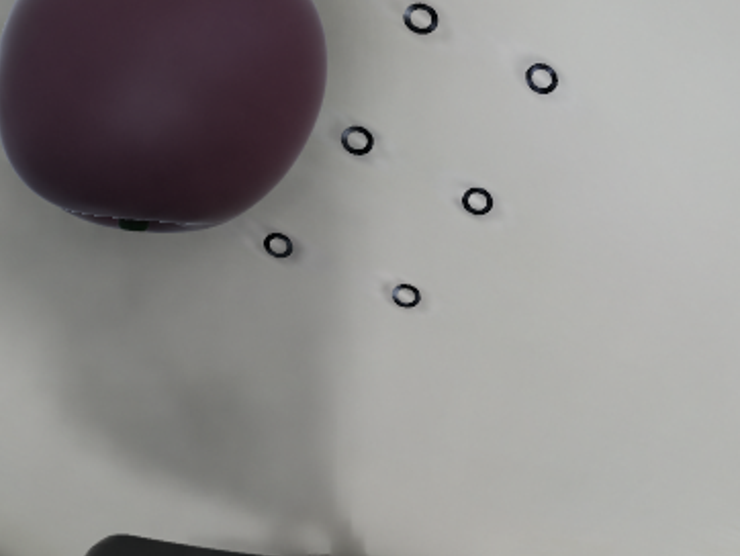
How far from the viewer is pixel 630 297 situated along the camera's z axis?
12.2 cm

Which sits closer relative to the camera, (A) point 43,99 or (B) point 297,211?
(A) point 43,99

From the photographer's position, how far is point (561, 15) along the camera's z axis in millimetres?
95

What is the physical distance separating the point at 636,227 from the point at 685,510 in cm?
11.5

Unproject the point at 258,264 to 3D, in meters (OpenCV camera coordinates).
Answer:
(-0.026, -0.003, 0.125)

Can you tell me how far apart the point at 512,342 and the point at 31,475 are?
179 mm

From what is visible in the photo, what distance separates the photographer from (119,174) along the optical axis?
0.199ft

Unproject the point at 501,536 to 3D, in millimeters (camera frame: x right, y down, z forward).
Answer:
(45, 87, 168)

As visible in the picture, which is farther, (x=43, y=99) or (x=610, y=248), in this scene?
(x=610, y=248)

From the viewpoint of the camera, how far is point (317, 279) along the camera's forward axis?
0.13m

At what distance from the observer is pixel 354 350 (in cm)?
13.5

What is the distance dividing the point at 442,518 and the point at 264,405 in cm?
7.0

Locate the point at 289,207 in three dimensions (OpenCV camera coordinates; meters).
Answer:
(-0.017, -0.015, 0.118)

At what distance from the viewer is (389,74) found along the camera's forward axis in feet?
0.34

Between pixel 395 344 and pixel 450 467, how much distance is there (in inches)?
1.84

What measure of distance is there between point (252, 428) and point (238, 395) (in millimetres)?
12

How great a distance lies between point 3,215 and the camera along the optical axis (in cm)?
12.2

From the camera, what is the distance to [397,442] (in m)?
0.15

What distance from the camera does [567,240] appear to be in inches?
4.60

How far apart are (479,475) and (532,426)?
0.02 meters

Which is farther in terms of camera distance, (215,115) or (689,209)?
(689,209)
